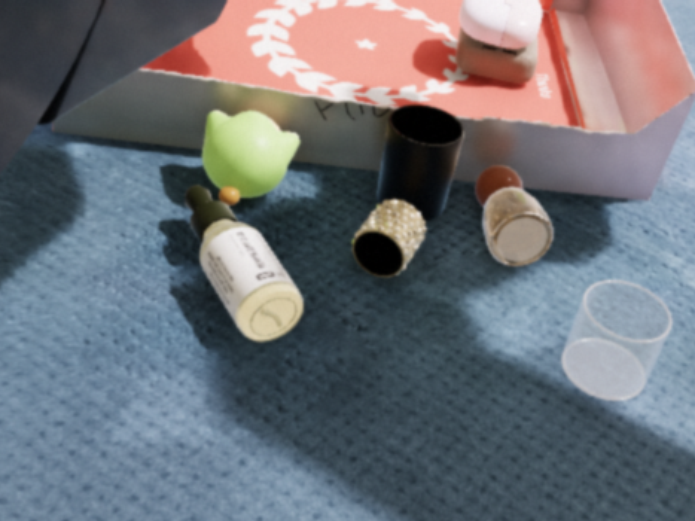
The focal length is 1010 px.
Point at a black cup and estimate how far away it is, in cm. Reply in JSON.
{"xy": [432, 133], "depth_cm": 48.9}
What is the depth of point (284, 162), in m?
0.461
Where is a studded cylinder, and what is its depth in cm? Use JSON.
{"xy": [371, 250], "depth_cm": 45.3}
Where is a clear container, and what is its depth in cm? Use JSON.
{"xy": [599, 344], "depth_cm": 40.0}
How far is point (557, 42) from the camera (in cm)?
66.1
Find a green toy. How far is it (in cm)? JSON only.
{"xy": [259, 160], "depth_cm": 44.9}
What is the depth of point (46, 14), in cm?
17.0
